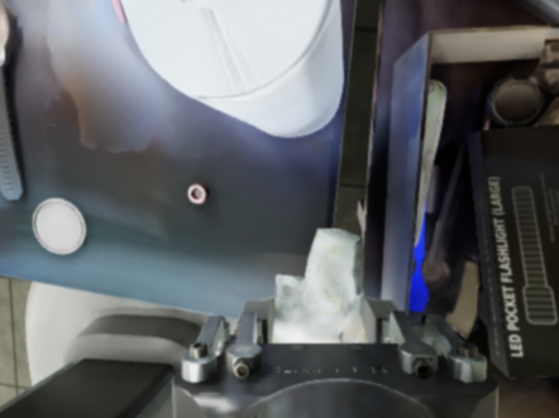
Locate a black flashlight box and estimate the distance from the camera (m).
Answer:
(526, 331), 0.290 m

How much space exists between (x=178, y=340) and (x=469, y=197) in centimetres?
45.8

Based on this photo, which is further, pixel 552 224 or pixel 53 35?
pixel 552 224

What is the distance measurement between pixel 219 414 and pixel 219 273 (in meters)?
0.20

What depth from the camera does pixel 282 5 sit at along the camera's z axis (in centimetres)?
10.6

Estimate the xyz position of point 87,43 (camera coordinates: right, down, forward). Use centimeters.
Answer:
(-13.6, -11.8, 28.2)

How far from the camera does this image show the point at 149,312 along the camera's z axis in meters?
0.66

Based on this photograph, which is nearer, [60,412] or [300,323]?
[300,323]

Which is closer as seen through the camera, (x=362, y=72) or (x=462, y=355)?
(x=462, y=355)

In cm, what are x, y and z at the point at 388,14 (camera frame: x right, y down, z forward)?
(10.5, -18.7, 37.8)

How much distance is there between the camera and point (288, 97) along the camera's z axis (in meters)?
0.14

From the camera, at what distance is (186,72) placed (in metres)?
0.12

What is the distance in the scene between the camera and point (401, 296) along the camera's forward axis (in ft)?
1.04

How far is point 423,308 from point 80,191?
338 millimetres

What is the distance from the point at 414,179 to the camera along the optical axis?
28.8 cm

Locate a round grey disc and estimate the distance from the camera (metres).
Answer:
(66, 221), 0.306 metres

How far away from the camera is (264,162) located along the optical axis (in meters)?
0.28

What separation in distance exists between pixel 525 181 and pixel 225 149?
250 millimetres

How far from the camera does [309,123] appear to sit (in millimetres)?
225
